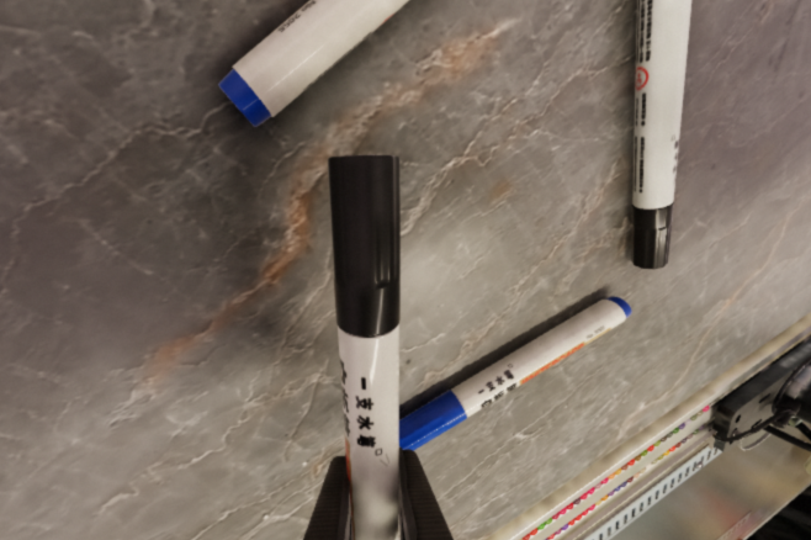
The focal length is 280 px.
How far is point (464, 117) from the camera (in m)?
0.099
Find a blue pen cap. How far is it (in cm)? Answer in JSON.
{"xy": [420, 429], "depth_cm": 12.7}
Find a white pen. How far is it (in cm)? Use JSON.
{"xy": [362, 366], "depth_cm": 5.7}
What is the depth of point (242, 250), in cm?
9.1
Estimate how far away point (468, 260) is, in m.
0.120
